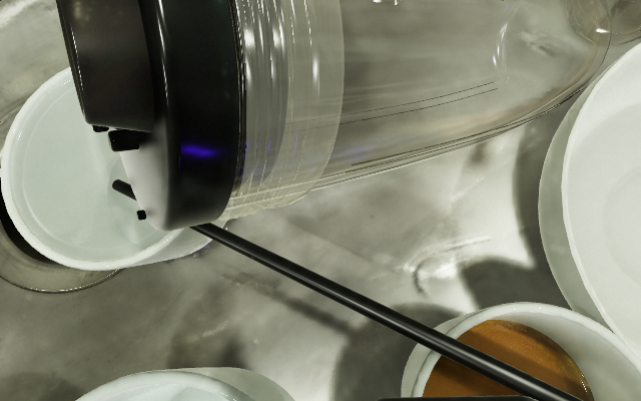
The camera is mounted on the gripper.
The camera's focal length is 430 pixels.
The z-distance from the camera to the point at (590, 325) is 14.9 cm.
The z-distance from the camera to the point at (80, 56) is 7.8 cm.
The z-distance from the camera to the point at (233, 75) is 8.5 cm.
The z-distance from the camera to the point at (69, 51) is 8.7 cm.
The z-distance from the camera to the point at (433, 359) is 14.9 cm.
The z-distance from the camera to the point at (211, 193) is 10.0 cm.
